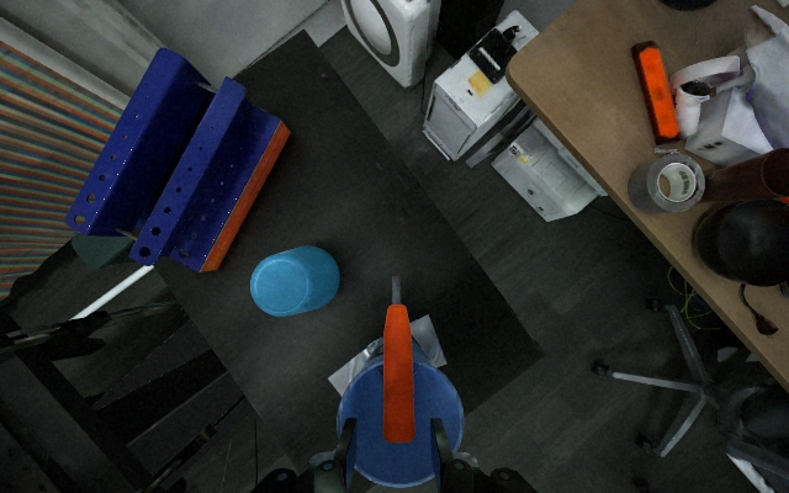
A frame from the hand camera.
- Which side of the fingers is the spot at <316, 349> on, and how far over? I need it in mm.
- left: 93 mm
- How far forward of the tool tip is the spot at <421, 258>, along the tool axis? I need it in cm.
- 16.1 cm
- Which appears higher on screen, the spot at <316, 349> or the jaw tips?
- the spot at <316, 349>
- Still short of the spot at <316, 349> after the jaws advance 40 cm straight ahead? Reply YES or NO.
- NO
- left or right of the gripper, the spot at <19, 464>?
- left
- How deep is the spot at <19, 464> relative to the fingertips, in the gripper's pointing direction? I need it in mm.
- 137 mm
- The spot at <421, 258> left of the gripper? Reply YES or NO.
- NO
